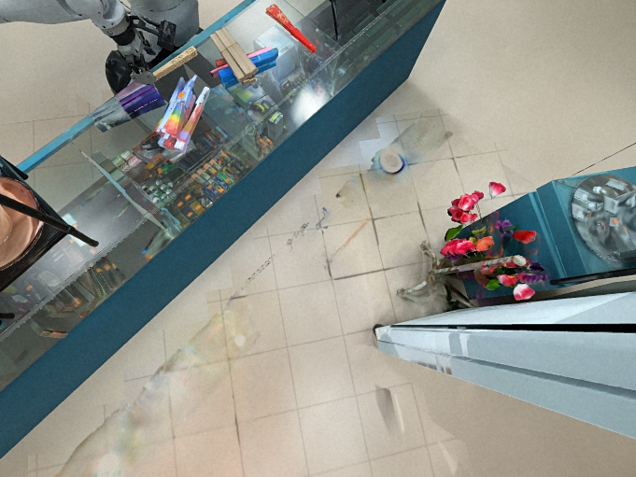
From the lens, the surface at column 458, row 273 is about 1.7 metres away.
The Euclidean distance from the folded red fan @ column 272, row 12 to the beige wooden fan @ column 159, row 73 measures 0.4 metres.
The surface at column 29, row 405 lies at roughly 1.4 metres from the camera.
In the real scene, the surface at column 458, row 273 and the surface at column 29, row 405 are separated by 2.0 metres, point to point.
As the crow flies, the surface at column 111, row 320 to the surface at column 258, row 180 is 0.8 metres.
